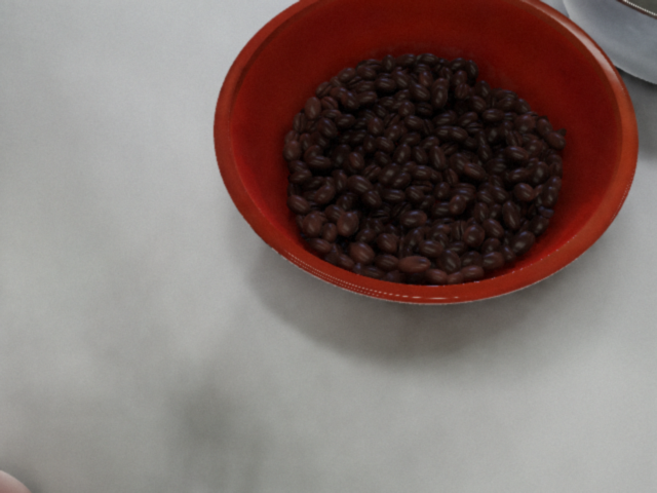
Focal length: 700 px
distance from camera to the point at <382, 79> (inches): 12.6
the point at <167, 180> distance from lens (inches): 13.0
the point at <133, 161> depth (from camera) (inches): 13.3
